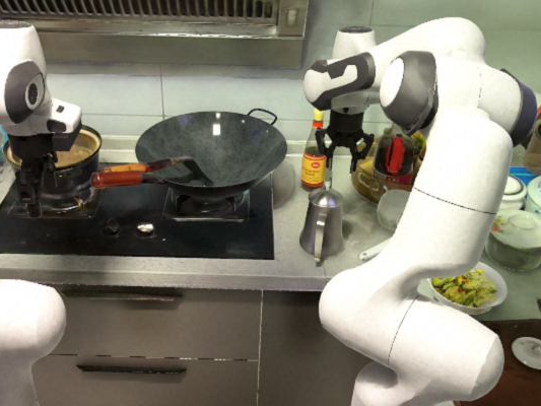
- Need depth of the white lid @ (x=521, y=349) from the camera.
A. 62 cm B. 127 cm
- B
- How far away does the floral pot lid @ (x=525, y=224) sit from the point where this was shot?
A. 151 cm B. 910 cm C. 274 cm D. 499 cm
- A
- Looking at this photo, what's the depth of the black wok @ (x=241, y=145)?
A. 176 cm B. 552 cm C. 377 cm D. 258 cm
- A
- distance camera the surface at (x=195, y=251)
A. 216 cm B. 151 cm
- B
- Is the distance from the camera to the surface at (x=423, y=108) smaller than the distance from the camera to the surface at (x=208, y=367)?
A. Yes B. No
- A
